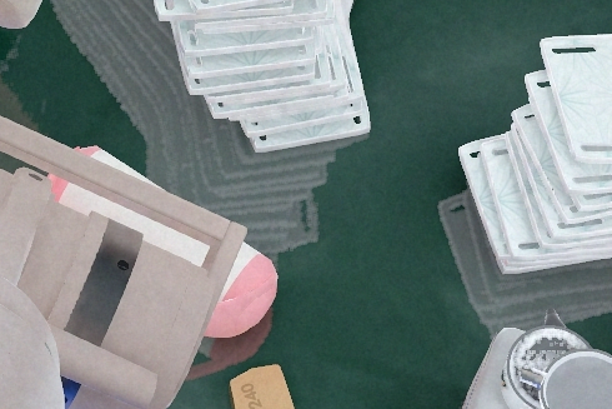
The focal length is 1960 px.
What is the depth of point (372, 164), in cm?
106.9
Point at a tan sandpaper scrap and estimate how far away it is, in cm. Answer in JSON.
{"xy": [271, 403], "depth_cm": 100.4}
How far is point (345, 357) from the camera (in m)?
1.022
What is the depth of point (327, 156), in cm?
107.1
